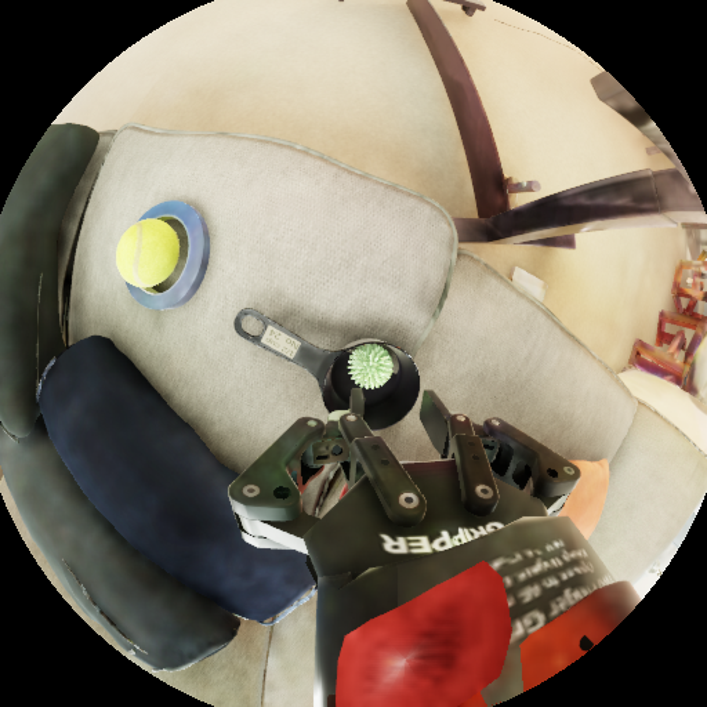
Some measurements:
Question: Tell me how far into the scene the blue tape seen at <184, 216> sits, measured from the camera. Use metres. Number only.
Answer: 0.180

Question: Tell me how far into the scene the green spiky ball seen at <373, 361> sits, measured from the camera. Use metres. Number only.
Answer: 0.222

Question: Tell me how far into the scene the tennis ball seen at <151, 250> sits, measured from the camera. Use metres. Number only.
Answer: 0.157

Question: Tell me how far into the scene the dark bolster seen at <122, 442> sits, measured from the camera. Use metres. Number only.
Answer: 0.164

